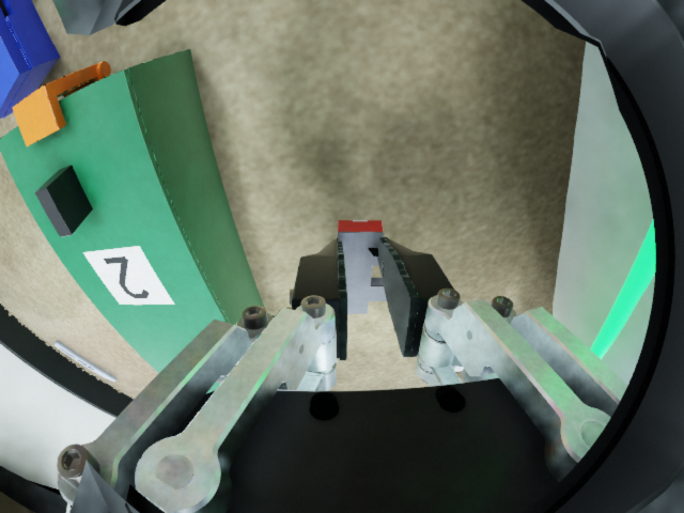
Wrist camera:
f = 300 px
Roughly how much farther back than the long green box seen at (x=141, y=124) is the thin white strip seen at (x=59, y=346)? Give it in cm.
20.5 centimetres
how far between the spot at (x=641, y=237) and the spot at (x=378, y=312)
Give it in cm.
19.7 centimetres
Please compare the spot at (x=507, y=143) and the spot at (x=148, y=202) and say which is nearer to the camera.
the spot at (x=148, y=202)
